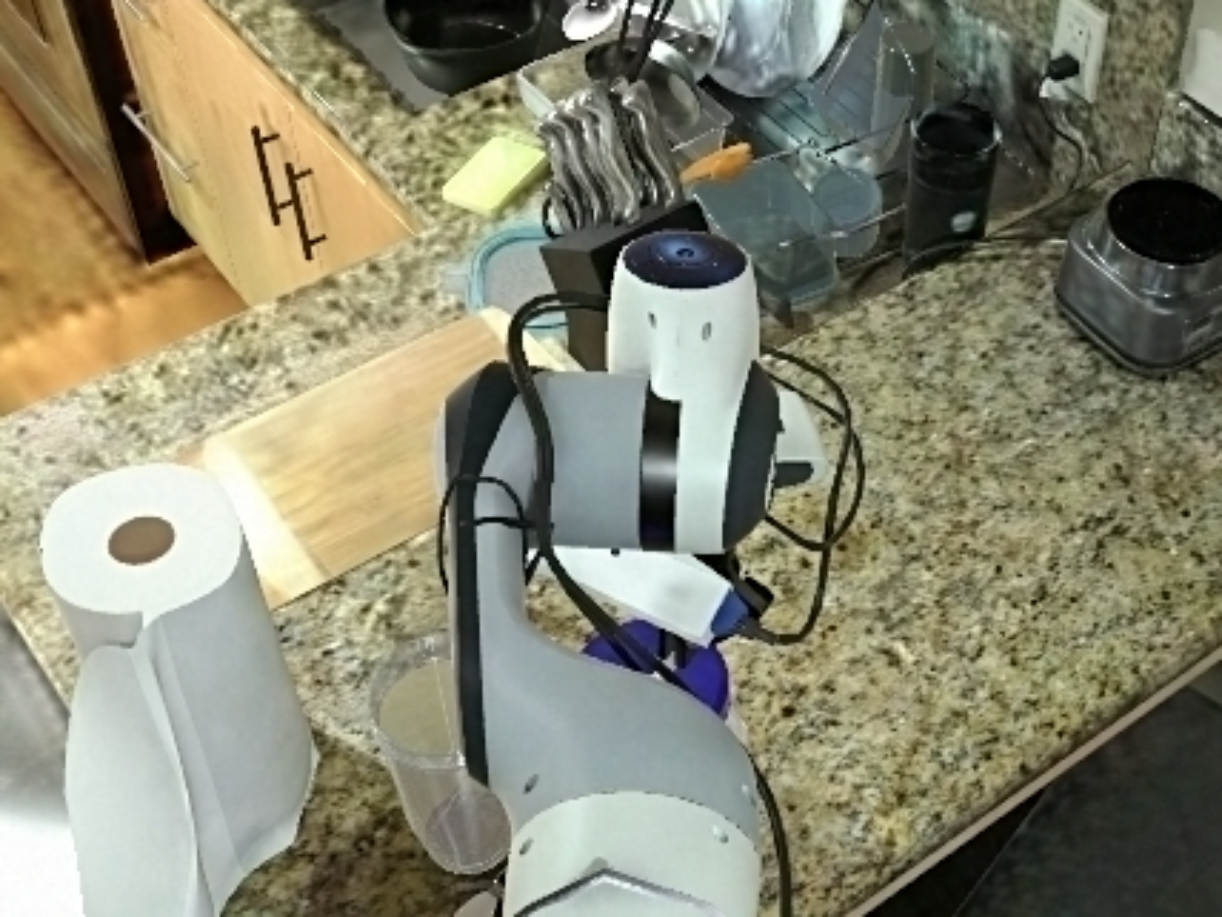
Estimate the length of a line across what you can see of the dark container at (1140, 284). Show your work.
True span ≈ 17.5 cm
Opposite edges: (1105, 204), (1213, 348)
Span in pixels = sqrt((1213 - 1105)^2 + (348 - 204)^2) = 180 px
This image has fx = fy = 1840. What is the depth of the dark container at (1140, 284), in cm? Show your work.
Depth = focal length * true span / span in pixels = 1840 * 17.5 / 180 = 178.9 cm
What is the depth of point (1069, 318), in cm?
182.5
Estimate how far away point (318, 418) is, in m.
1.81
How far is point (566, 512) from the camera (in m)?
0.97
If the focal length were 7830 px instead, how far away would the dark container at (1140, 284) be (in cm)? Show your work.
Depth = focal length * true span / span in pixels = 7830 * 17.5 / 180 = 761.2 cm
